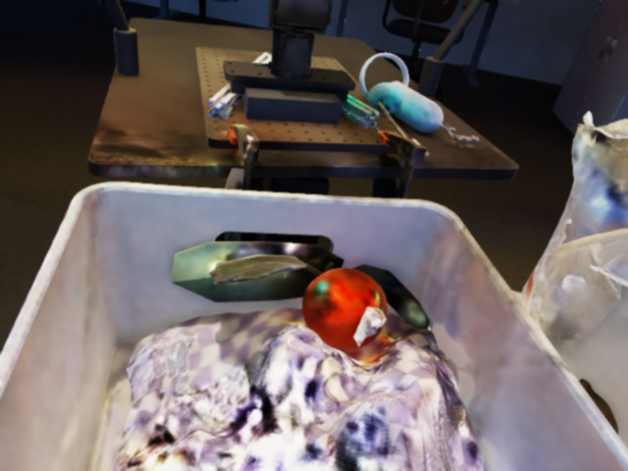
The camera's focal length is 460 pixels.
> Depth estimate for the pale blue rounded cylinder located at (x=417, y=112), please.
approximately 29.3 inches
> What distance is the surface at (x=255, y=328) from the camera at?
approximately 15.1 inches
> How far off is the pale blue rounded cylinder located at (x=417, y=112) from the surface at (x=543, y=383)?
approximately 21.7 inches
